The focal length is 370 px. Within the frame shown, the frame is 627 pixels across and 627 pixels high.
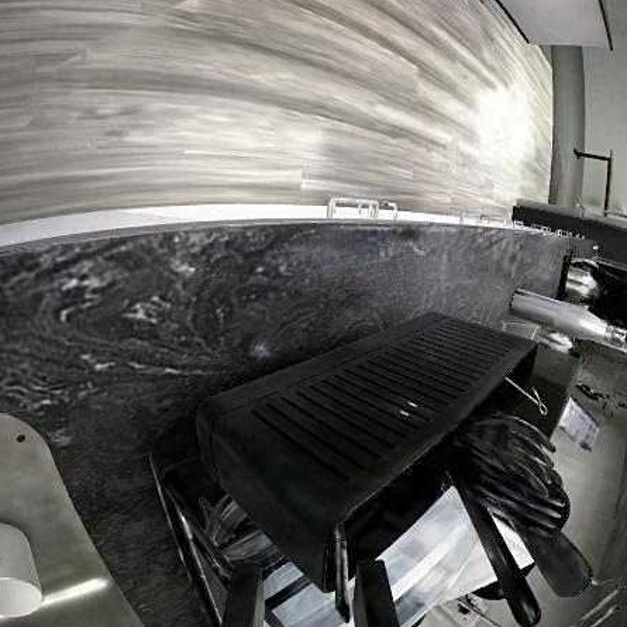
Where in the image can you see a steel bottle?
(561, 319)

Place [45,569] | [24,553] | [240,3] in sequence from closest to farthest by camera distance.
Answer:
[24,553], [45,569], [240,3]

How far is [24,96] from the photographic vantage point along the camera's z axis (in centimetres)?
61.3

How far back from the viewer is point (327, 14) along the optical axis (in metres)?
1.139

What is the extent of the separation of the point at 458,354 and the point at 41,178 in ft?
3.340

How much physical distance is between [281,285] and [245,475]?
15.4 cm

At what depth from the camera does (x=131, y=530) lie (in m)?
0.232

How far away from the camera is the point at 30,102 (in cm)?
63.0

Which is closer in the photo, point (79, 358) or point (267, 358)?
point (79, 358)

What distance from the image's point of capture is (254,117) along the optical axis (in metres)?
1.101

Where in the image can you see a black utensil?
[569,581]

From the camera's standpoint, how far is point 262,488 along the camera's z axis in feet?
0.465

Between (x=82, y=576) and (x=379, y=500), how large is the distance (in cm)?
47.0

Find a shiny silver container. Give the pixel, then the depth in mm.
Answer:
[584, 283], 1089 mm

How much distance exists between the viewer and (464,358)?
0.780 ft

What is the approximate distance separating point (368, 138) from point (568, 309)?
119.3 cm

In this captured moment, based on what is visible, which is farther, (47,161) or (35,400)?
(47,161)

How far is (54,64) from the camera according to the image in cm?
63.2

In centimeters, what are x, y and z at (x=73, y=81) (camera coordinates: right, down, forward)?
(-63.0, -63.5, 68.9)

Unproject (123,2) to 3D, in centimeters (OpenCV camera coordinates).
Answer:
(-53.1, -90.9, 67.7)
